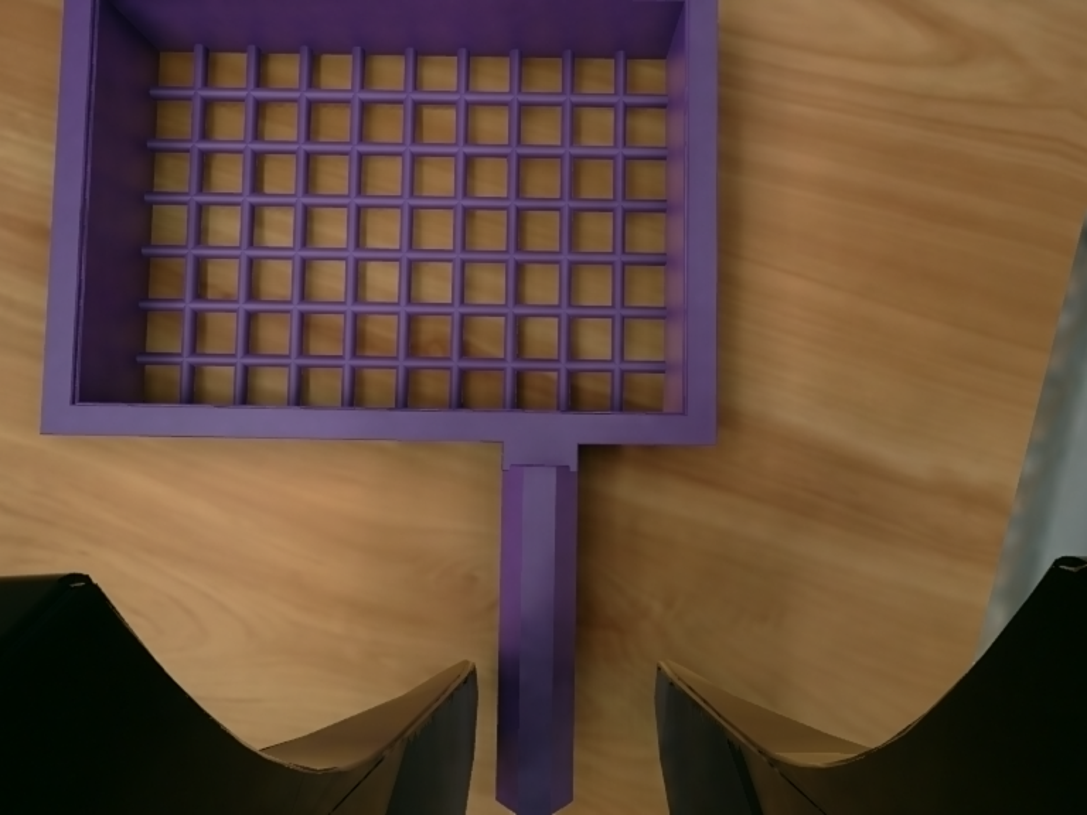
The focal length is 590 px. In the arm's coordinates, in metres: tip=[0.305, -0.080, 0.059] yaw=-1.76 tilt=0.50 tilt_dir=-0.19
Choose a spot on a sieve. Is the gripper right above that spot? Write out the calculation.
Sieve: at (96, 82)
Spot straight below the gripper: (552, 640)
Gap right in the image ~ -0.099 m
Gap up in the image ~ 0.124 m
Image right, in the arm's axes = (cos(yaw), sin(yaw)) = (cos(-1.76), sin(-1.76)) = (-0.188, -0.982)
Image up, in the arm's axes = (-sin(yaw), cos(yaw)) = (0.982, -0.188)
Move = gap right * image right + gap up * image up = -0.099 * (-0.188, -0.982) + 0.124 * (0.982, -0.188) = (0.140, 0.074) m
Target = tip + move = (0.305, -0.080) + (0.140, 0.074) = (0.445, -0.006) m
Length of the move = sqrt(0.140**2 + 0.074**2) = 0.158 m
Lined up (within 0.02 m)? 0.158 >= 0.02, so no
